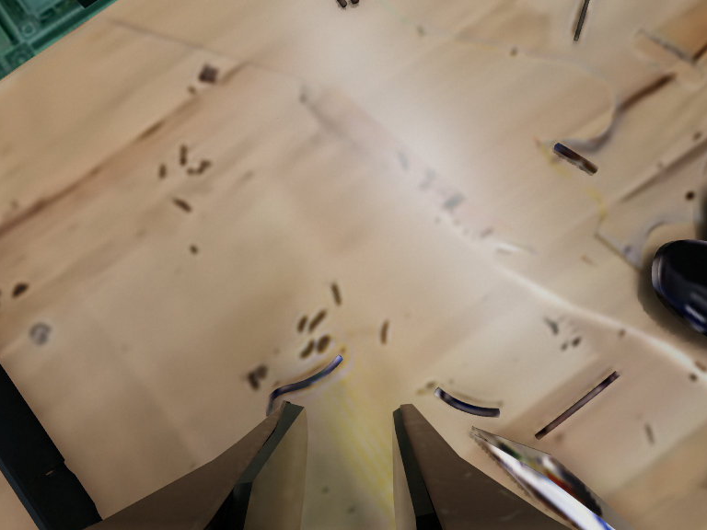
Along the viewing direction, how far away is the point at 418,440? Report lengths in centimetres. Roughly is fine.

Roughly 9 centimetres from the viewpoint.

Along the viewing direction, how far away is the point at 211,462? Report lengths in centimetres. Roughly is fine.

Roughly 8 centimetres from the viewpoint.

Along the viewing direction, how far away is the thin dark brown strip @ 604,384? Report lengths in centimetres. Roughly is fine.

Roughly 19 centimetres from the viewpoint.

